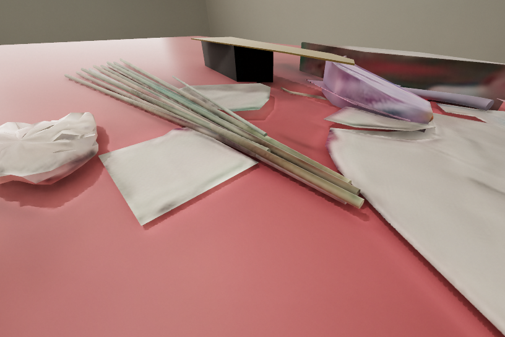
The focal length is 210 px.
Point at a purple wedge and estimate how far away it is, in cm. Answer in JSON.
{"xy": [388, 98], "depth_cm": 24.3}
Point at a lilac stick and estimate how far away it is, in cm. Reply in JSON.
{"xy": [465, 100], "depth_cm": 29.6}
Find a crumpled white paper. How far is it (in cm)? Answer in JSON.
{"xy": [56, 140], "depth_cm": 16.1}
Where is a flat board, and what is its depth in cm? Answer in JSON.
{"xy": [281, 48], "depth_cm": 34.8}
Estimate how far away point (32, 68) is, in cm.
50.1
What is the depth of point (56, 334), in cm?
8.6
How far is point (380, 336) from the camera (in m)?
0.087
